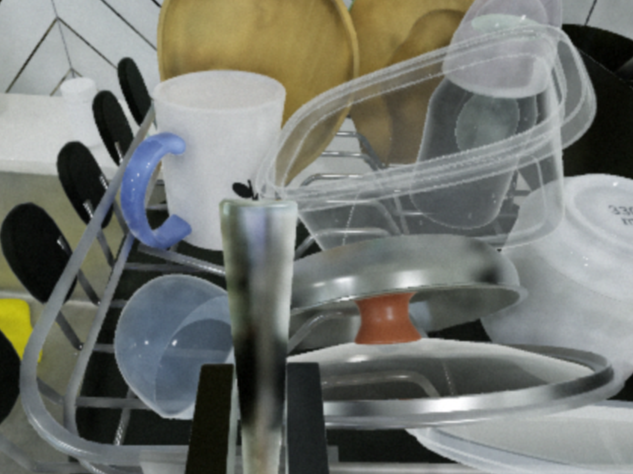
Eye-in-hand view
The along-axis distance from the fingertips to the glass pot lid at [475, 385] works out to 22 mm.
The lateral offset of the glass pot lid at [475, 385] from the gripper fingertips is 62 mm right.
